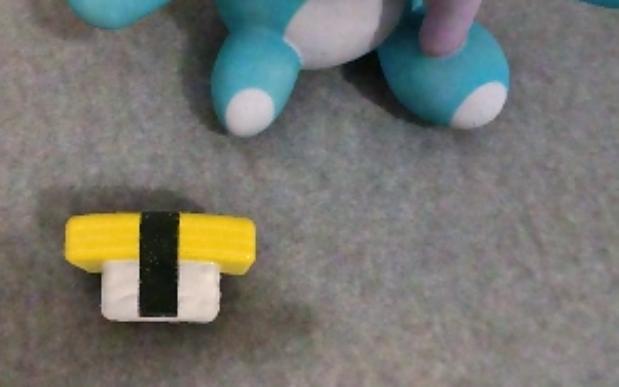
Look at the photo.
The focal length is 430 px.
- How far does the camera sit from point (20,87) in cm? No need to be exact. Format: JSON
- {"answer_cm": 13}
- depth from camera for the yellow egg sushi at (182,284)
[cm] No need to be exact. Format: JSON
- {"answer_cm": 9}
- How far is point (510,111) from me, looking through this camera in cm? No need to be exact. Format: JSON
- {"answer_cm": 15}
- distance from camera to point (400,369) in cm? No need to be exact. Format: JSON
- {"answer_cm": 11}
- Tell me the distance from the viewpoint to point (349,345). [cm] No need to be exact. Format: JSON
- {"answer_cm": 11}
